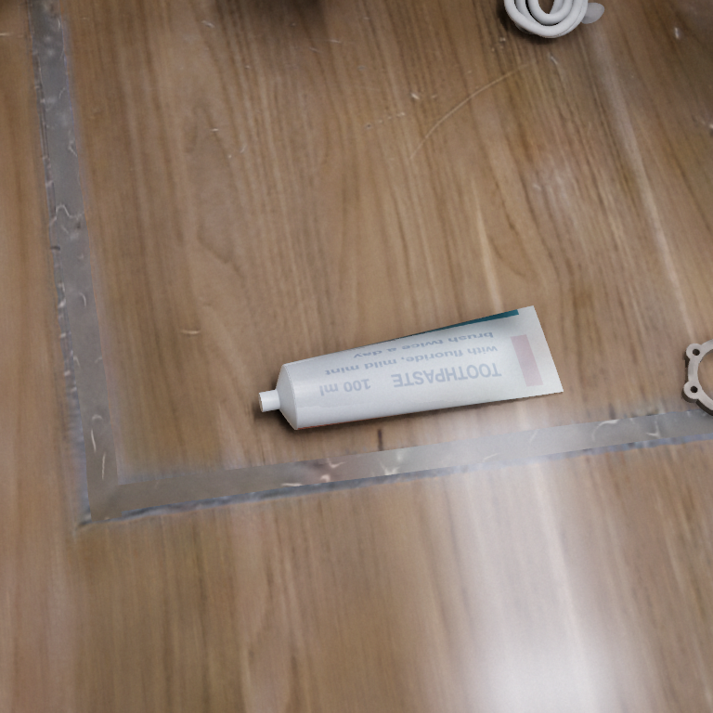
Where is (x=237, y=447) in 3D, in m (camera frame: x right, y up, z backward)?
(-0.067, -0.051, -0.807)

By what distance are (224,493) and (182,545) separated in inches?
1.46

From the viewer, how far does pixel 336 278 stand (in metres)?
0.856

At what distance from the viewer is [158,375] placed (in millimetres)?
826

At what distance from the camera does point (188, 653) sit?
755 mm

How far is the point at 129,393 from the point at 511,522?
0.228 meters

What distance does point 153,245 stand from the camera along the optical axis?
86.3 cm

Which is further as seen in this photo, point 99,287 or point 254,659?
point 99,287

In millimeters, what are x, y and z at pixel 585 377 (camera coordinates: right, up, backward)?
(133, -12, -830)

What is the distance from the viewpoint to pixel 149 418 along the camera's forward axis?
814 millimetres

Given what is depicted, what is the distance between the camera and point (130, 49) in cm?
92.7

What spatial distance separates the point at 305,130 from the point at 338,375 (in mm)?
189

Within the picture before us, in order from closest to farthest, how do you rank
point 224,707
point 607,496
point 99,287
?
point 224,707, point 607,496, point 99,287

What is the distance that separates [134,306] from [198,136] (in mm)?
125

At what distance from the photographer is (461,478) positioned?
801 mm

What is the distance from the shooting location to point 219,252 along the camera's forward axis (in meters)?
0.862

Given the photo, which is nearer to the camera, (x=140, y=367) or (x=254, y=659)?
(x=254, y=659)
